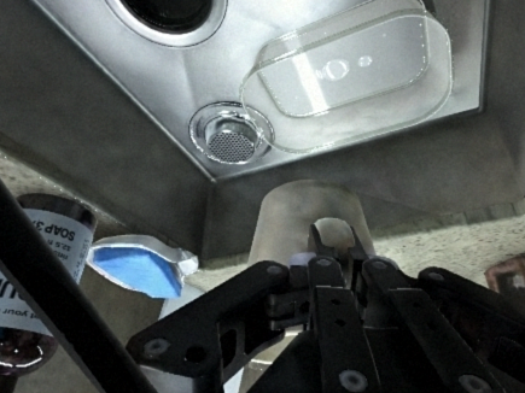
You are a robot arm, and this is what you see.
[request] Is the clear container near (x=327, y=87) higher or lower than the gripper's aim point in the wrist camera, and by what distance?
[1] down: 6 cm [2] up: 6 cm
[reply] 2
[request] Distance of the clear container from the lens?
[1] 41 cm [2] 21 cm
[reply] 1
